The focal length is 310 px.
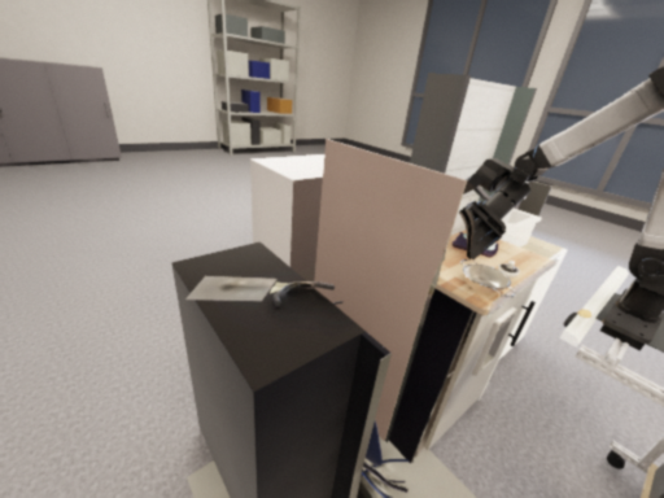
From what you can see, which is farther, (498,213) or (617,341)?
(498,213)

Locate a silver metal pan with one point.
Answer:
[475, 274]

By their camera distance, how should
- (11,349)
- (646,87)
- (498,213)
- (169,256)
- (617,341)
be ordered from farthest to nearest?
(169,256) > (11,349) > (498,213) > (617,341) > (646,87)

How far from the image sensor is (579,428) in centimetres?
108.0

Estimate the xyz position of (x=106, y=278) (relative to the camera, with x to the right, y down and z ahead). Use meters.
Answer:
(-1.137, 0.148, 1.575)

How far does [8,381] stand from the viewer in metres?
1.033

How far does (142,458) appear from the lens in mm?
871

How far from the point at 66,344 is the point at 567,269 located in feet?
9.238

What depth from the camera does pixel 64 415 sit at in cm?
95.4

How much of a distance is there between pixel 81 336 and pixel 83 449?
0.508 meters

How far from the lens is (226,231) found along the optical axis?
2.165 m

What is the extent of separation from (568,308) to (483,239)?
56.47 inches

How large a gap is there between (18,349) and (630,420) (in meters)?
2.251

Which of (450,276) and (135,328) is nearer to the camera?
(450,276)

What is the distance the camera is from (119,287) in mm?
1521

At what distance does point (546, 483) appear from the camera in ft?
2.998

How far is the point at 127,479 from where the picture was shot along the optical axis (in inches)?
32.44

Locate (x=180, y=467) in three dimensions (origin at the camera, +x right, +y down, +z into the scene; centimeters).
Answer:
(-41.7, 60.3, 86.0)
